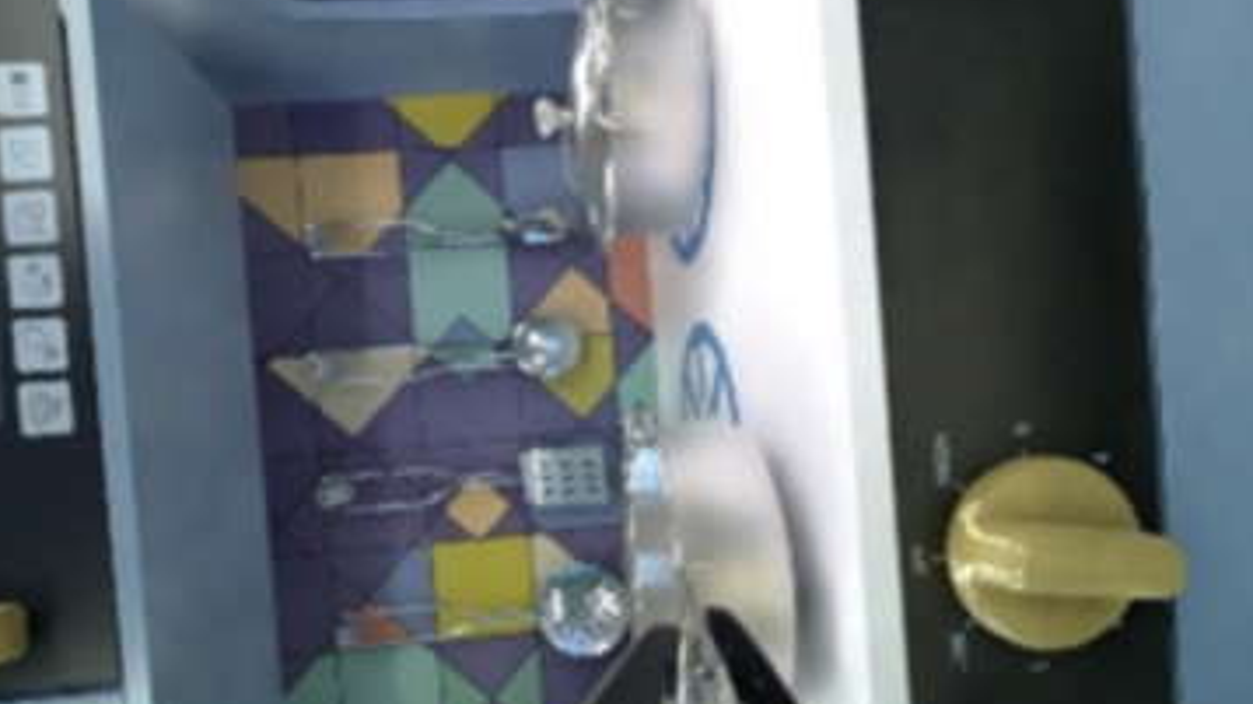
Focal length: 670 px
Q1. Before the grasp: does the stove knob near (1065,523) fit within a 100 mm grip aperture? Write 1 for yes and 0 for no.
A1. 1

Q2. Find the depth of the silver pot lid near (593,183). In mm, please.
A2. 238 mm

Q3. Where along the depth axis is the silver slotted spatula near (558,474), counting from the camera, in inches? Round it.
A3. 13 in

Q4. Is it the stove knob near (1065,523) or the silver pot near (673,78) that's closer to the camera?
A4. the stove knob

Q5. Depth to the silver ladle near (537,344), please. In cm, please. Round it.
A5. 34 cm

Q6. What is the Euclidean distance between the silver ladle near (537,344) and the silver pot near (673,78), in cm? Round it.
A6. 16 cm

